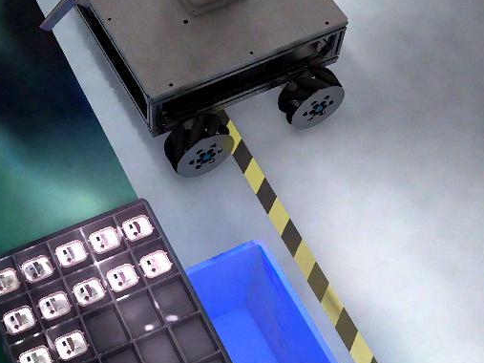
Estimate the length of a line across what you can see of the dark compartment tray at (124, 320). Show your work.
Actual size ≈ 31.1 cm
Opposite edges: (6, 360), (192, 286)
Apparent size = √((192 - 6)² + (360 - 286)²) = 200 px
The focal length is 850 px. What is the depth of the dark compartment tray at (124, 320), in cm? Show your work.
Distance from the camera = focal length · actual size / apparent size = 850 · 31.1 / 200 = 132.2 cm
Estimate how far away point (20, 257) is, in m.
1.408
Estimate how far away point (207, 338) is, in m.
1.353
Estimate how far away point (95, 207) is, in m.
1.471
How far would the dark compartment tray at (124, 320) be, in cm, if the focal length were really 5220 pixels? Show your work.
Distance from the camera = focal length · actual size / apparent size = 5220 · 31.1 / 200 = 811.7 cm
